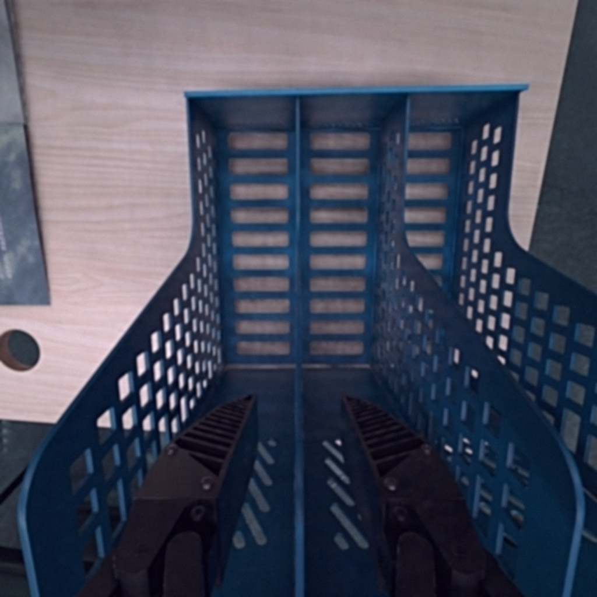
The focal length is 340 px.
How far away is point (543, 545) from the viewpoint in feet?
0.37

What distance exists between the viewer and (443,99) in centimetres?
26.4

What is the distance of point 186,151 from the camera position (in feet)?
1.13

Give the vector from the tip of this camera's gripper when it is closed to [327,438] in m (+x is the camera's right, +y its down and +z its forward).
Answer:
(0.021, 0.049, 0.097)

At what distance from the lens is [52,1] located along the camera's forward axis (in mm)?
320

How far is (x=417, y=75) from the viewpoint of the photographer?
1.086 ft

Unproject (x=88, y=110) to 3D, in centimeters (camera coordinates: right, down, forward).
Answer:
(-21.1, -18.8, 33.7)

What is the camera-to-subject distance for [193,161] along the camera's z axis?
0.863 feet

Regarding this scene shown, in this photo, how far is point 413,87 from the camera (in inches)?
9.61

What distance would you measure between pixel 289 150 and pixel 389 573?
336 millimetres

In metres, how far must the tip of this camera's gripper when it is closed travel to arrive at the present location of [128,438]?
0.08

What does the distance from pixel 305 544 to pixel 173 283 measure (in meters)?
0.17

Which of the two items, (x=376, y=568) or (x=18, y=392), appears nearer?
(x=376, y=568)

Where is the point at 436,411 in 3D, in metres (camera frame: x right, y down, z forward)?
(0.082, 0.067, 0.199)

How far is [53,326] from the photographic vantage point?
1.230 feet

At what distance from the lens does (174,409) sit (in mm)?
222

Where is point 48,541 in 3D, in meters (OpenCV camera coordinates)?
(-0.082, 0.079, 0.110)

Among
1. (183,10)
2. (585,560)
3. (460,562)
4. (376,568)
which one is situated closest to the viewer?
(460,562)

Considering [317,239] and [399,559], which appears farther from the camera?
[317,239]

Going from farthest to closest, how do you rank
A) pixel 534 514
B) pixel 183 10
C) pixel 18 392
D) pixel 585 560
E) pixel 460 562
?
pixel 18 392 > pixel 183 10 > pixel 585 560 > pixel 534 514 > pixel 460 562

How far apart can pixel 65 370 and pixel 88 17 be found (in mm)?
364

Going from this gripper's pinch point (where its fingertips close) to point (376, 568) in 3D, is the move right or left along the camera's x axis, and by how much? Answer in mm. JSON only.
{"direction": "right", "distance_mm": 22}

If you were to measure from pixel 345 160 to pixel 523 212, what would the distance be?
0.644 feet

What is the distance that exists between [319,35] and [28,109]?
0.30 m

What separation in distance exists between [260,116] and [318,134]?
7.0 cm

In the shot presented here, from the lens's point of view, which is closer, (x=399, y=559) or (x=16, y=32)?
(x=399, y=559)

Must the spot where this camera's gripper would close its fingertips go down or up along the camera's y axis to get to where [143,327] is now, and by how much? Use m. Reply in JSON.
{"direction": "up", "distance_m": 0.039}
